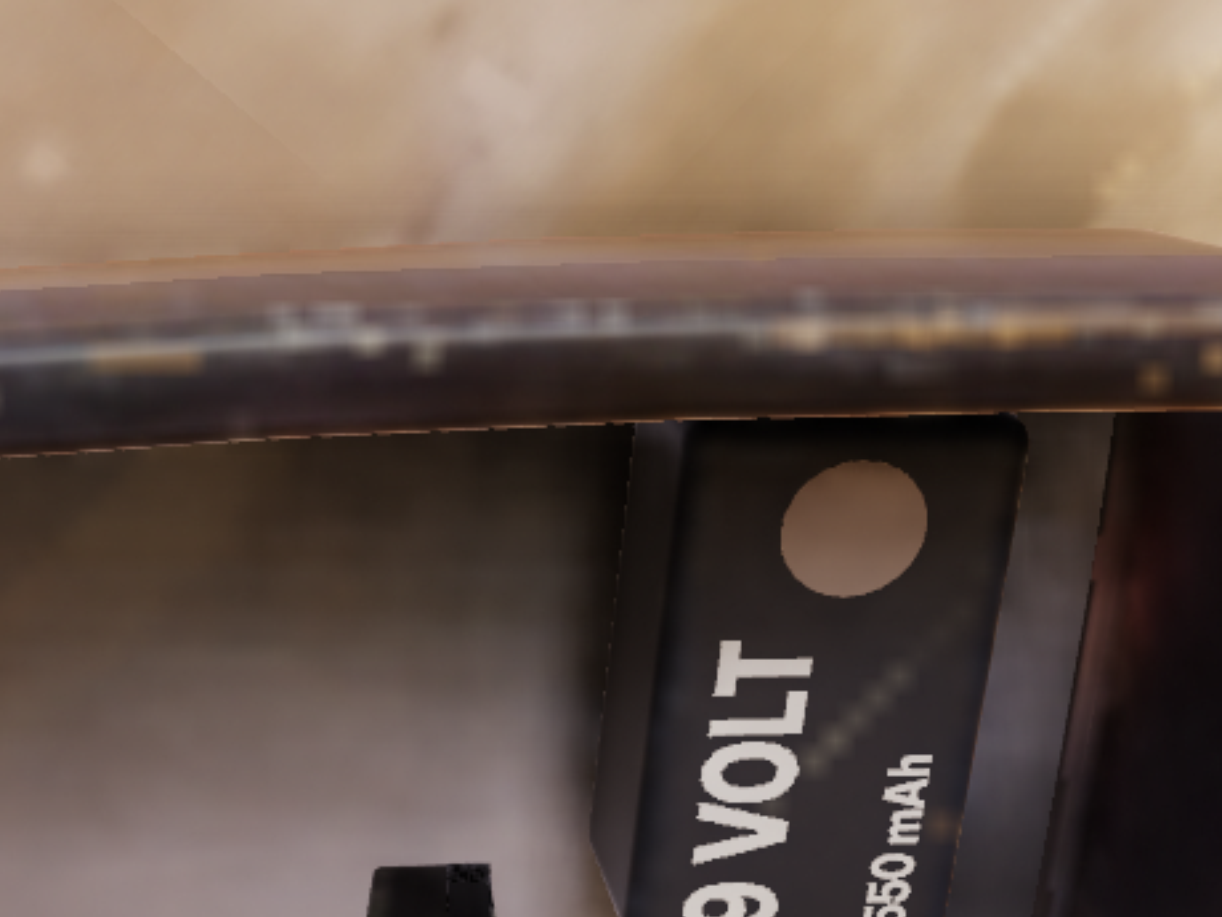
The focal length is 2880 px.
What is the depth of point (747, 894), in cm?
22.1
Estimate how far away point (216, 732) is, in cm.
22.8
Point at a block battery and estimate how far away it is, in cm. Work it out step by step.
Pixel: (814, 748)
Opposite edges: (608, 655), (985, 698)
Span in the image = √((985 - 608)² + (698 - 655)²) = 379 px
Real span ≈ 2.9 cm
Depth = focal length · real span / span in the image = 2880 · 2.9 / 379 = 22.0 cm
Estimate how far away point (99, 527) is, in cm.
21.9
